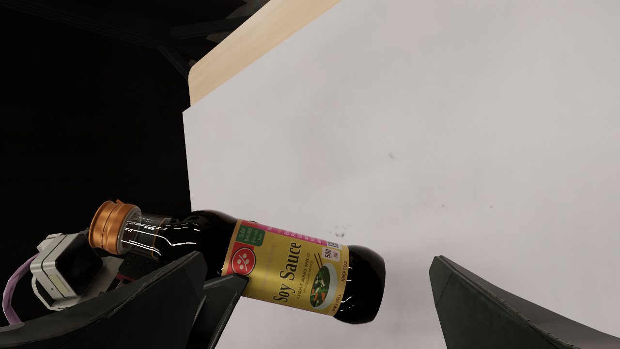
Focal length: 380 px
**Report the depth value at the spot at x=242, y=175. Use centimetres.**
64.9 centimetres.

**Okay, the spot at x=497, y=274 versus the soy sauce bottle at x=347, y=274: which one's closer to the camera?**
The soy sauce bottle at x=347, y=274.

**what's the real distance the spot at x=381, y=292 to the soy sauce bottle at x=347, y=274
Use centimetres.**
3.1 centimetres.

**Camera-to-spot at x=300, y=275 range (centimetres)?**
29.4 centimetres.

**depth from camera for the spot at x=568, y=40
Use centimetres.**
33.3 centimetres.

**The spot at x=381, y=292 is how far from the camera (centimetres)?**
30.0 centimetres.

